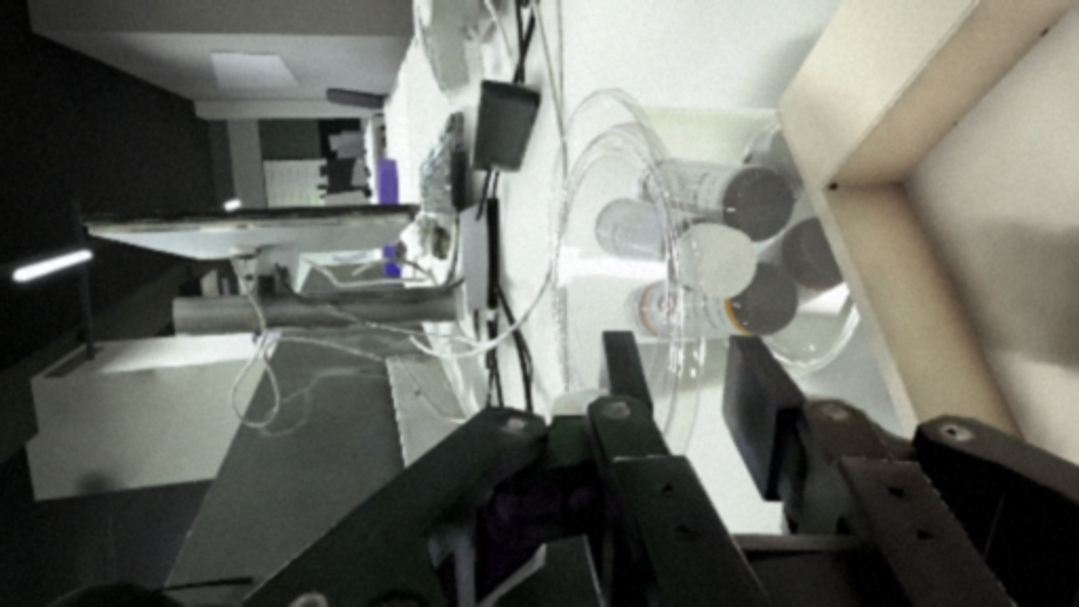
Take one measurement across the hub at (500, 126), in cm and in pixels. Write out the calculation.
Real span ~ 5.2 cm
Edge pixels: (474, 123), (532, 130)
Span in the image = sqrt((532 - 474)**2 + (130 - 123)**2) = 58 px
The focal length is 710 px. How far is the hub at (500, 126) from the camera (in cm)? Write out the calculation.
Distance = focal length * real span / span in the image = 710 * 5.2 / 58 = 63.7 cm
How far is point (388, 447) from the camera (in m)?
1.20
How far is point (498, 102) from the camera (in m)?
0.60
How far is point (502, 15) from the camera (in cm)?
73.0
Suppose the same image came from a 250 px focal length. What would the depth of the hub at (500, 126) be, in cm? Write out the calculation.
Distance = focal length * real span / span in the image = 250 * 5.2 / 58 = 22.4 cm
